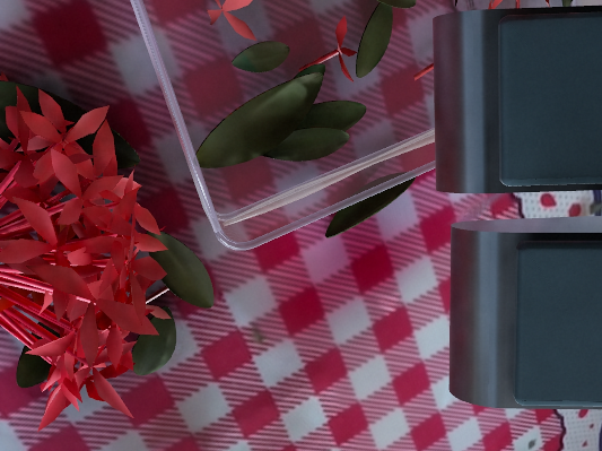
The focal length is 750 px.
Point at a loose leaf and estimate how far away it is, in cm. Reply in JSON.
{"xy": [267, 54], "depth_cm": 16.0}
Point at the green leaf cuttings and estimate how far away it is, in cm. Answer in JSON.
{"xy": [269, 126], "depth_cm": 15.8}
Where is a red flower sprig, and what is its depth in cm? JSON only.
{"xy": [69, 286], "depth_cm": 12.9}
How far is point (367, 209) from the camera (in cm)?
18.6
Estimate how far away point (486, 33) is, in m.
0.10
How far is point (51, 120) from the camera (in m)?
0.14
